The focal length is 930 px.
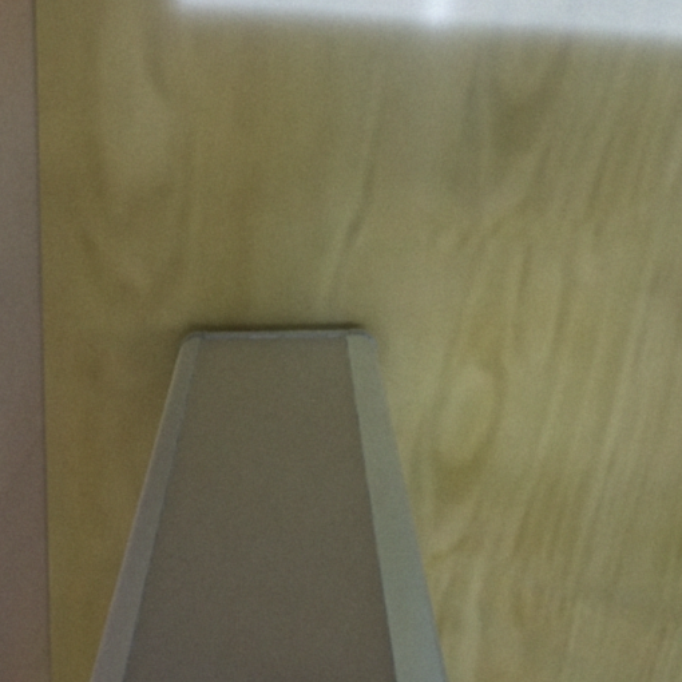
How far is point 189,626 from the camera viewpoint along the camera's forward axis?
8.96 inches

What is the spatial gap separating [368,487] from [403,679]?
0.269ft

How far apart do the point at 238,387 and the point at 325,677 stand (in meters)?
0.156

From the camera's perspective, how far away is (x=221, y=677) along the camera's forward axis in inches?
8.34

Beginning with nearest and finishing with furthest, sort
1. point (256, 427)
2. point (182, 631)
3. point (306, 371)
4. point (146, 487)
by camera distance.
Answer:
point (182, 631)
point (146, 487)
point (256, 427)
point (306, 371)

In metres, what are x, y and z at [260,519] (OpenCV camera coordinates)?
(-0.024, 0.053, 0.271)

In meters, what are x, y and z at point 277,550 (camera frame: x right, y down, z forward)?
(-0.018, 0.059, 0.257)

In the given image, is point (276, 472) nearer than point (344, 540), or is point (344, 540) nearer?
point (344, 540)

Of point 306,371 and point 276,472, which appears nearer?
point 276,472

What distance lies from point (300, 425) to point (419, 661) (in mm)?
121

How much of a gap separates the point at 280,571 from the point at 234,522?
0.027 m

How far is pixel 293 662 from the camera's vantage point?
217 millimetres

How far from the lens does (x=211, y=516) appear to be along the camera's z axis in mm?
272

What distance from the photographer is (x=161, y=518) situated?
0.886ft

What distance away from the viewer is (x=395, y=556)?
25.4 cm

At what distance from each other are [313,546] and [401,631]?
4.2cm

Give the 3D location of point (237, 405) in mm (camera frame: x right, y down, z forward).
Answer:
(-38, 24, 338)

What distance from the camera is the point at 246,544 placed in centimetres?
25.9

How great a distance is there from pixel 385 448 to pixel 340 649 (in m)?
0.097

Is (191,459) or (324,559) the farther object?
(191,459)

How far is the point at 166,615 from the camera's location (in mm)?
231

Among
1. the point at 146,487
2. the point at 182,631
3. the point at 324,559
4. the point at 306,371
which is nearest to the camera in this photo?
the point at 182,631

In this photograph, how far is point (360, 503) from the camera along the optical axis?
279mm
